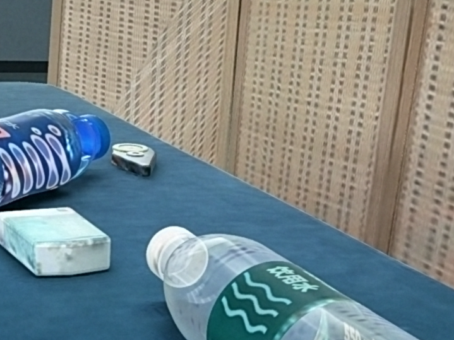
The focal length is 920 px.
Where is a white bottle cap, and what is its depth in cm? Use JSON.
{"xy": [156, 251], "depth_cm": 52.9}
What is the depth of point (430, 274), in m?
1.035
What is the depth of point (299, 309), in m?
0.395
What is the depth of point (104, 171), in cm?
86.4
